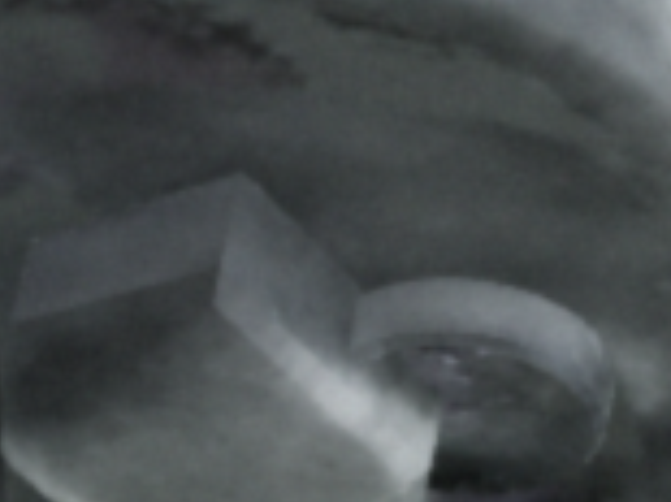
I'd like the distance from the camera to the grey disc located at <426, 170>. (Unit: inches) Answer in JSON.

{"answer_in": 4.7}

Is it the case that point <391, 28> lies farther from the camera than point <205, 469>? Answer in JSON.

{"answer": false}

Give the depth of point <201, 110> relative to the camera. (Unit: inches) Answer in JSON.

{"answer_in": 4.6}

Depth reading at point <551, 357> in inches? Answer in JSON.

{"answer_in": 4.8}

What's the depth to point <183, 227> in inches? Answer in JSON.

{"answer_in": 4.7}

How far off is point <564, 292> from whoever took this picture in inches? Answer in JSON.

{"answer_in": 5.0}

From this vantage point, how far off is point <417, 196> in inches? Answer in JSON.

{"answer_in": 4.8}

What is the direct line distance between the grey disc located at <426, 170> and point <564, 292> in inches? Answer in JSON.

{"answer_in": 0.6}

